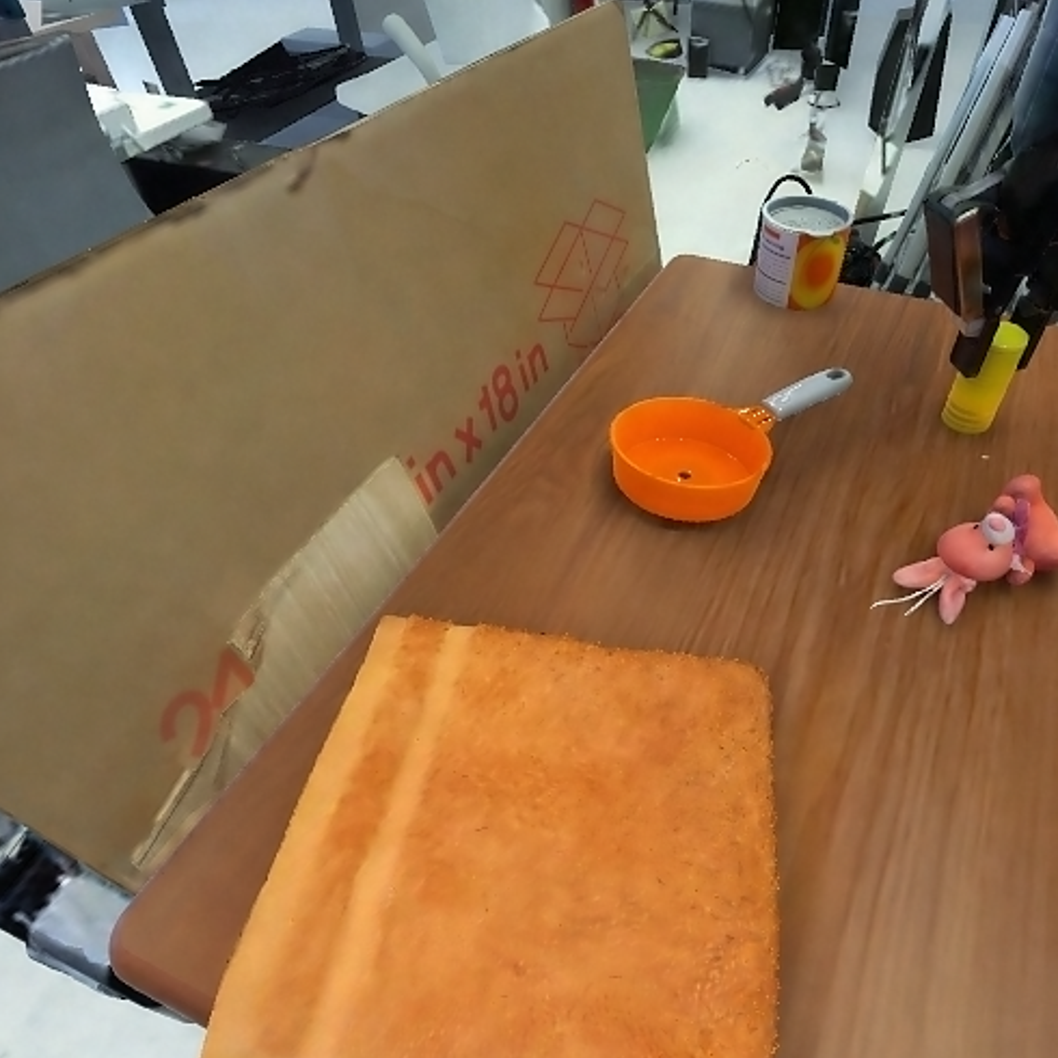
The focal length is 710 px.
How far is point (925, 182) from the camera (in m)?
1.182
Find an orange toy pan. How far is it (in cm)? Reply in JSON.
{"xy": [724, 450], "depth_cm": 42.7}
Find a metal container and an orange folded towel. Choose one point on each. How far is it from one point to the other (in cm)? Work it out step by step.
Metal container: pixel (823, 210), depth ≈ 53.7 cm
Orange folded towel: pixel (443, 903), depth ≈ 23.5 cm
Offset across the image ≈ 44.6 cm
Depth offset = 53.7 − 23.5 = 30.2 cm
Straight-line distance = √(offset across the image² + depth offset²) = √(44.6² + 30.2²) = 53.9 cm
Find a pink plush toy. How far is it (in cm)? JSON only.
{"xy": [968, 547], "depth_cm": 34.5}
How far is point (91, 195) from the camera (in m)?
0.949
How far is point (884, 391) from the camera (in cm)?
47.3
